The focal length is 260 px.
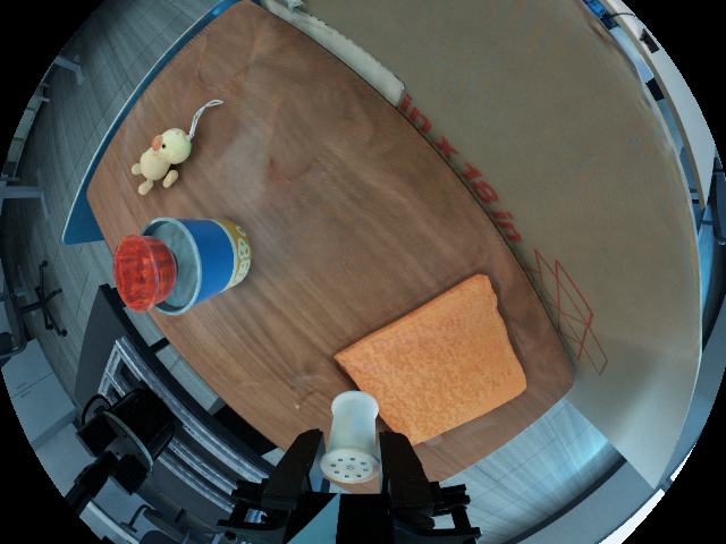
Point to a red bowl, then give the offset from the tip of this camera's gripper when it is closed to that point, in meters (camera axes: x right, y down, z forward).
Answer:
[135,271], offset (-0.148, -0.091, 0.011)

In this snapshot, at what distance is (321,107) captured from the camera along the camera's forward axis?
0.613 feet

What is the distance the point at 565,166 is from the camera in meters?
0.086

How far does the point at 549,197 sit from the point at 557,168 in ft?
0.084

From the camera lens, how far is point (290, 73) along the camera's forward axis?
0.180 m

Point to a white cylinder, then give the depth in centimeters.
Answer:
(353, 430), 11.3 centimeters

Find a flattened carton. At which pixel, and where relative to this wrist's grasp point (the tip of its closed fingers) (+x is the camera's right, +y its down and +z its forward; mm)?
[499, 113], offset (75, -171, -16)

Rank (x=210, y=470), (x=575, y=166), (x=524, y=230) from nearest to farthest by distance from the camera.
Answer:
(x=575, y=166)
(x=524, y=230)
(x=210, y=470)

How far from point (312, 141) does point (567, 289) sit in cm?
23.8

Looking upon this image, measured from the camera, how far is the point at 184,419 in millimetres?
255

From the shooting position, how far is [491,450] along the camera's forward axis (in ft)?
0.817

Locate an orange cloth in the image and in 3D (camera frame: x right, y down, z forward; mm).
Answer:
[407, 377], at (41, 96, 219)

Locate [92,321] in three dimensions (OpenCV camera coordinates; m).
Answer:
(-0.455, 0.083, 0.257)

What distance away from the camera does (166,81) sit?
0.574 feet

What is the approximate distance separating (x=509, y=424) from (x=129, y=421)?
46.4 cm

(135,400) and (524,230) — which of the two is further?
(135,400)

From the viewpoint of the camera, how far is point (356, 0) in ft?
0.304

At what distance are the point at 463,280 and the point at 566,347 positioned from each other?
0.166 metres

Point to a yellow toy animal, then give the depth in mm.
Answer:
(155, 168), 172 mm

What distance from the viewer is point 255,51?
0.174 metres

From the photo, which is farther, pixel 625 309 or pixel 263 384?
pixel 263 384

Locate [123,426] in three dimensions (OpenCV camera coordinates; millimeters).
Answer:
(-278, 180, 167)
